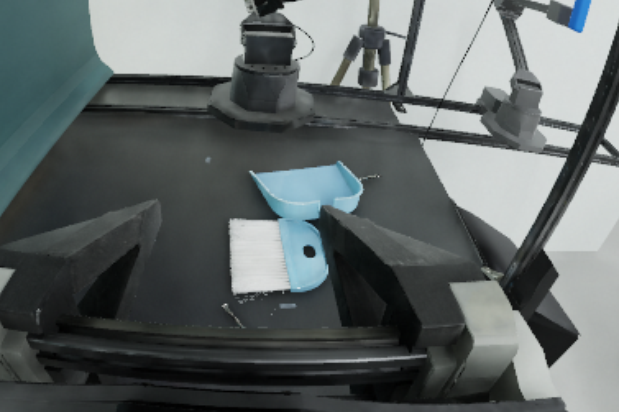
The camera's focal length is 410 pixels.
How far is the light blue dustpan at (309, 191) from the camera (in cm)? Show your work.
Actual span ≈ 14.9 cm
Endpoints: (264, 197), (362, 186)
Span in the image = √((362 − 264)² + (197 − 186)²) = 99 px
Distance = focal length × actual span / span in the image = 410 × 14.9 / 99 = 61.7 cm
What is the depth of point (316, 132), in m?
0.771
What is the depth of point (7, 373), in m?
0.078
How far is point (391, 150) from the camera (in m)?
0.740
